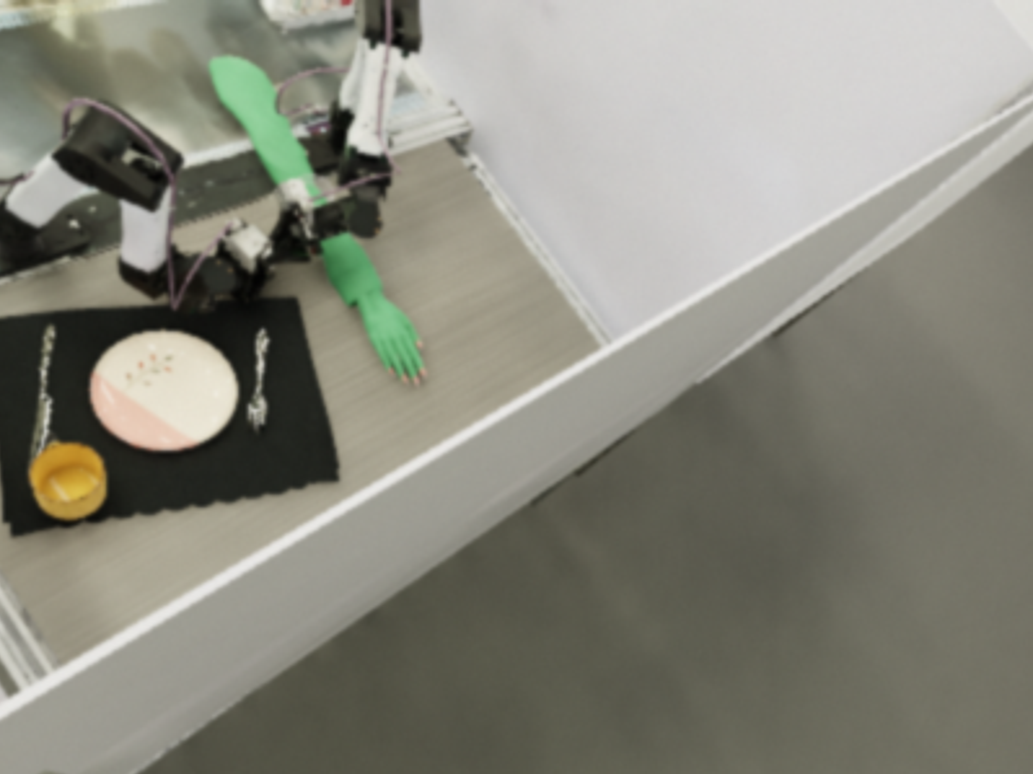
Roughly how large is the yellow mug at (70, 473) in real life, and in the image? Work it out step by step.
Actual size ≈ 10.5 cm
Edge pixels: (52, 514), (84, 445)
Size in pixels = √((84 - 52)² + (514 - 445)²) = 76 px
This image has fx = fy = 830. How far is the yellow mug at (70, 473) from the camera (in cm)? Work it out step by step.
Depth = focal length · actual size / size in pixels = 830 · 10.5 / 76 = 114.7 cm
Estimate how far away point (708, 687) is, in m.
2.401
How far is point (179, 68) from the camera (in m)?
1.592
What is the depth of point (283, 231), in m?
1.435
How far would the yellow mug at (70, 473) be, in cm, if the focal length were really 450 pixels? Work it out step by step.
Depth = focal length · actual size / size in pixels = 450 · 10.5 / 76 = 62.2 cm
